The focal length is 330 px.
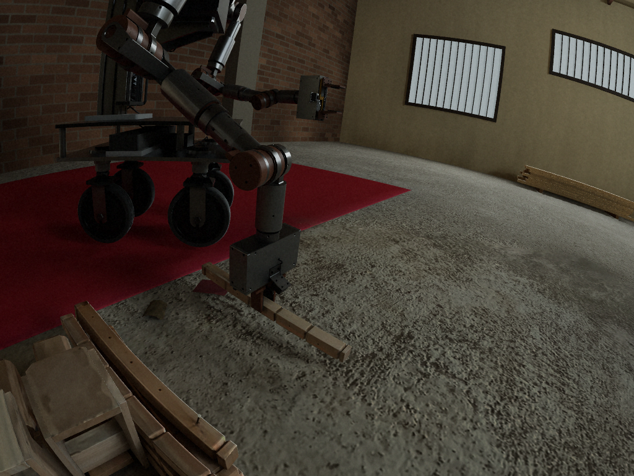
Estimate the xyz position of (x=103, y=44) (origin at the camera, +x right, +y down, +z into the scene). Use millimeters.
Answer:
(-325, -294, 360)

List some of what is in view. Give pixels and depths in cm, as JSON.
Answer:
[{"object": "wooden bar", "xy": [112, 349], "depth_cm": 38.5}, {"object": "pale wooden grooved rod", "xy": [334, 344], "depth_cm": 55.6}]

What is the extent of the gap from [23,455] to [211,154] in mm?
788

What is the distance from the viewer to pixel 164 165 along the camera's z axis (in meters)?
2.21

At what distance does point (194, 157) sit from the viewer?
30.02 inches

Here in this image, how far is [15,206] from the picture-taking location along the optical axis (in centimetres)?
108.7

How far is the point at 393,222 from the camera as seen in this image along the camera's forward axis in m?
1.51

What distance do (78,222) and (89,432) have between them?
1031 mm

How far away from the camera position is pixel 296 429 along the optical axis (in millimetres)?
433

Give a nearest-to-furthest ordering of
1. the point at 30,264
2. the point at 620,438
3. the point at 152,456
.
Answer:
the point at 152,456 → the point at 620,438 → the point at 30,264

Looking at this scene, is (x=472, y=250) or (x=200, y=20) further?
(x=472, y=250)

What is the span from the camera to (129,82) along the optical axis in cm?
77.4

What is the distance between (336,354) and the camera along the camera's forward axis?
551 millimetres

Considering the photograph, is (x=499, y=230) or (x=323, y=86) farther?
(x=499, y=230)

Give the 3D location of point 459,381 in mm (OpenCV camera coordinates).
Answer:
(280, 282, 557)

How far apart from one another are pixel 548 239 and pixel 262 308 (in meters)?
1.84

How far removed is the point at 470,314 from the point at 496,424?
0.38 metres

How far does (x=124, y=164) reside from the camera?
1.02 metres
